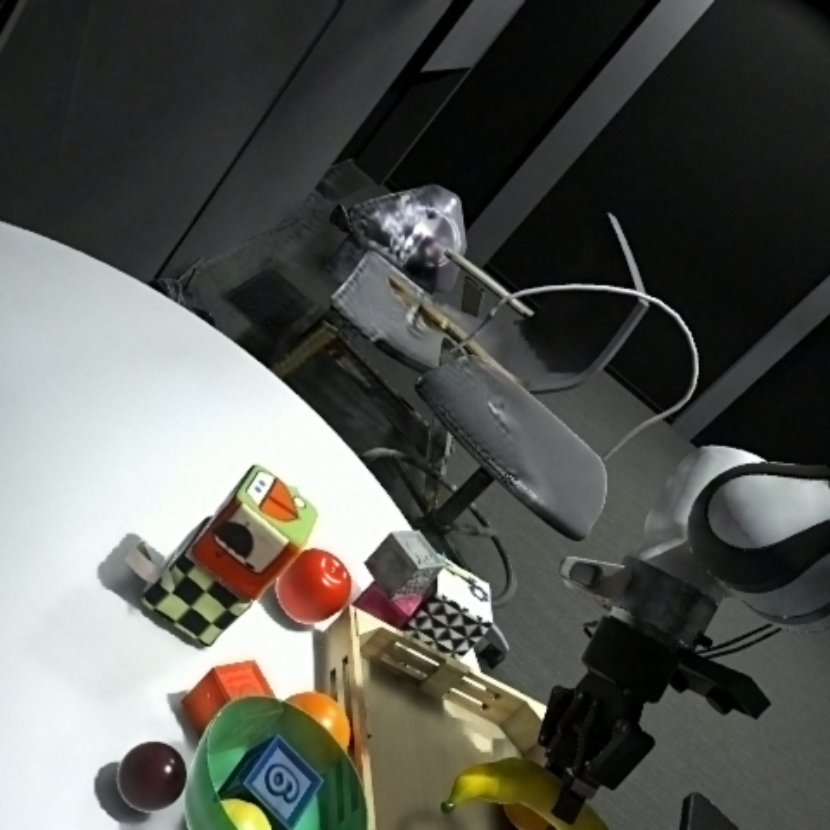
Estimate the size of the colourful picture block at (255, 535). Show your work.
Physical size ≈ 10.6 cm
Edge pixels: (221, 579), (292, 488)
Apparent size = √((292 - 221)² + (579 - 488)²) = 115 px
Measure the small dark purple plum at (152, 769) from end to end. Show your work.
Physical size ≈ 5.0 cm
Edge pixels: (152, 742), (152, 812)
Apparent size = 812 - 742 = 70 px
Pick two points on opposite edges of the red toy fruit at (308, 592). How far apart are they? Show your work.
Physical size ≈ 7.8 cm
Edge pixels: (288, 613), (340, 561)
Apparent size = √((340 - 288)² + (613 - 561)²) = 74 px
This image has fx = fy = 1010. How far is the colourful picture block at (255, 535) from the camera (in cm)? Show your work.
Distance = focal length × physical size / apparent size = 1010 × 10.6 / 115 = 93.1 cm
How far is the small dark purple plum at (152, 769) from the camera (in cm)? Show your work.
Distance = focal length × physical size / apparent size = 1010 × 5.0 / 70 = 72.1 cm
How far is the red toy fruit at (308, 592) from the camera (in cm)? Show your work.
Distance = focal length × physical size / apparent size = 1010 × 7.8 / 74 = 106.5 cm
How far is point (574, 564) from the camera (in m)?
0.92
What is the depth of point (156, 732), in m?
0.85
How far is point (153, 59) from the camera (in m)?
1.73
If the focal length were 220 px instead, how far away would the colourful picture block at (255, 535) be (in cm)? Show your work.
Distance = focal length × physical size / apparent size = 220 × 10.6 / 115 = 20.3 cm
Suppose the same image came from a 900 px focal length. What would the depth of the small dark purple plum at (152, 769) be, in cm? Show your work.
Distance = focal length × physical size / apparent size = 900 × 5.0 / 70 = 64.3 cm
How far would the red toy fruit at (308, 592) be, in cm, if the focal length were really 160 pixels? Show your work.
Distance = focal length × physical size / apparent size = 160 × 7.8 / 74 = 16.9 cm
